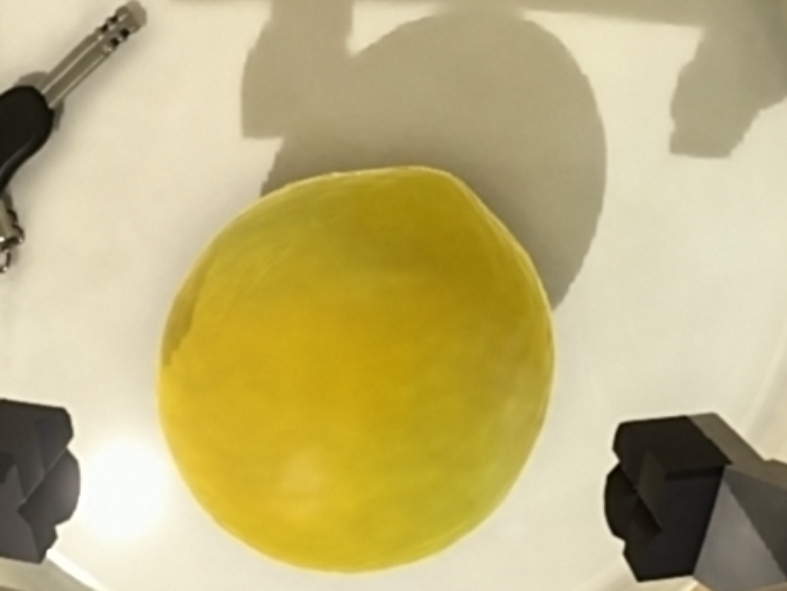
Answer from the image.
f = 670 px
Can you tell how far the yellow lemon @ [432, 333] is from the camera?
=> roughly 9.0 cm
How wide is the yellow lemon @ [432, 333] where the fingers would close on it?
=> roughly 6.4 cm
